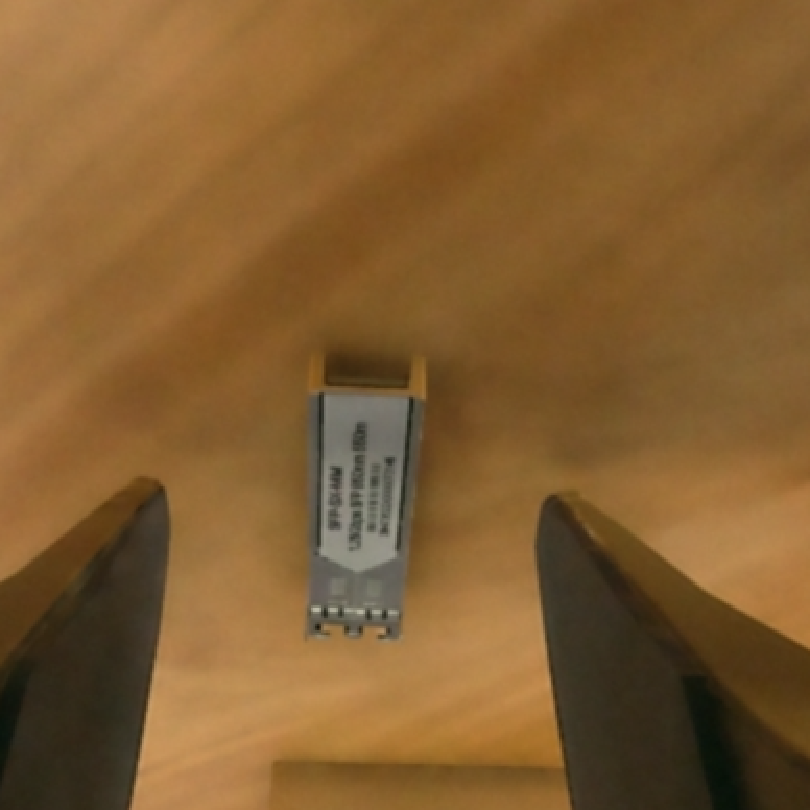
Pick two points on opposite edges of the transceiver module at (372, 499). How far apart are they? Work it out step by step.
Real span ≈ 1.3 cm
Opposite edges: (309, 496), (413, 501)
Span in the image = sqrt((413 - 309)^2 + (501 - 496)^2) = 104 px
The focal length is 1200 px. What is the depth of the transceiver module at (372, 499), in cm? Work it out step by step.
Depth = focal length * real span / span in the image = 1200 * 1.3 / 104 = 15.0 cm
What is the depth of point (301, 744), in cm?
22.5
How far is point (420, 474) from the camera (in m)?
0.160
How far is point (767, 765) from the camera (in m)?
0.074
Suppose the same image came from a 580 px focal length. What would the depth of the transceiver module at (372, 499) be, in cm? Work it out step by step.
Depth = focal length * real span / span in the image = 580 * 1.3 / 104 = 7.2 cm
